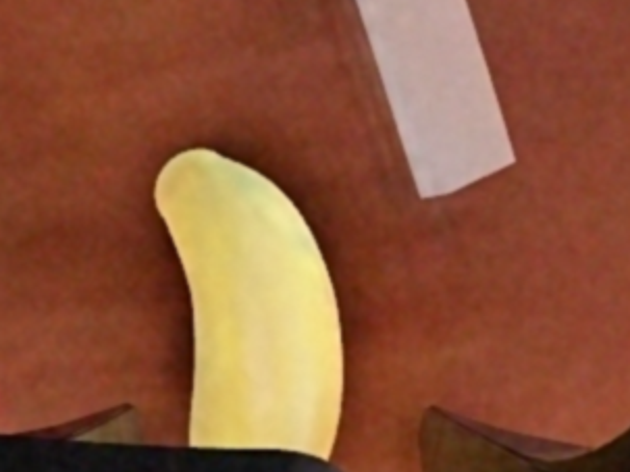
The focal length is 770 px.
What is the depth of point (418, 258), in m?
0.173
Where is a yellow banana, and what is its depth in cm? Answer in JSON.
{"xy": [294, 350], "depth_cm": 14.7}
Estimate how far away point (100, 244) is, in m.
0.171
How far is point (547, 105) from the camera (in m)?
0.174
